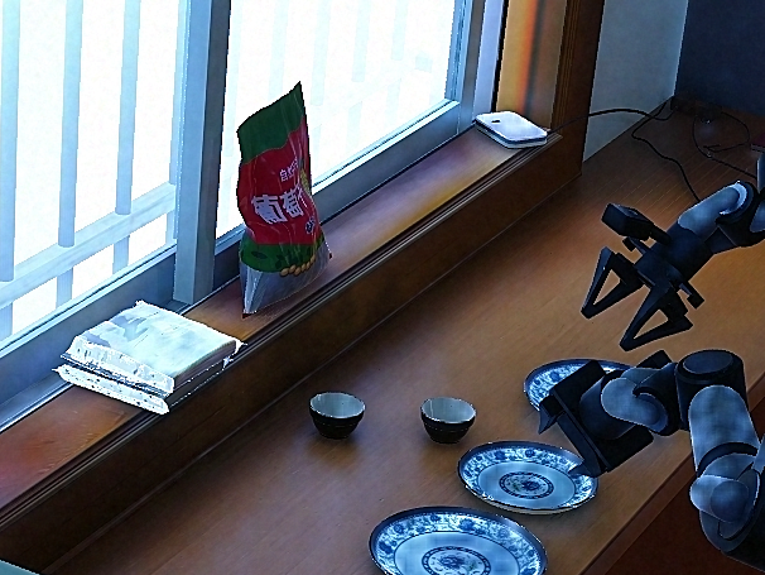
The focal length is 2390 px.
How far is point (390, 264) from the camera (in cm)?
286.9
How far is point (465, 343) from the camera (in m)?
2.86
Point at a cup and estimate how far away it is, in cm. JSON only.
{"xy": [455, 421], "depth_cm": 265.2}
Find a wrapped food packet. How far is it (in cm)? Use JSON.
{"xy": [158, 336], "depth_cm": 249.8}
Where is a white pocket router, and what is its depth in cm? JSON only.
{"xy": [511, 124], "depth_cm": 322.6}
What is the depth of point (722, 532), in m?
2.00
